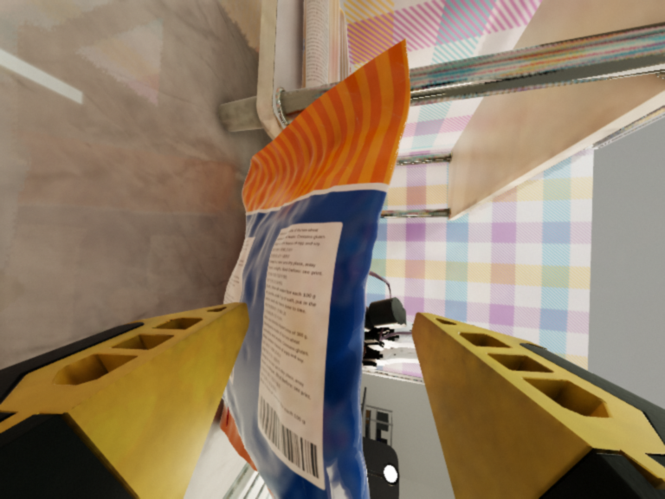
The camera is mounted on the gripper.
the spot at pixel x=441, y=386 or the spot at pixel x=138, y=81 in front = The spot at pixel x=441, y=386
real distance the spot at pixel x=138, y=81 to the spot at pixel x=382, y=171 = 6.8 inches
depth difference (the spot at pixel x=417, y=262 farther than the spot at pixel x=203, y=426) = 34.2 inches
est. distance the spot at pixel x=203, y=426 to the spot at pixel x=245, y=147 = 9.7 inches
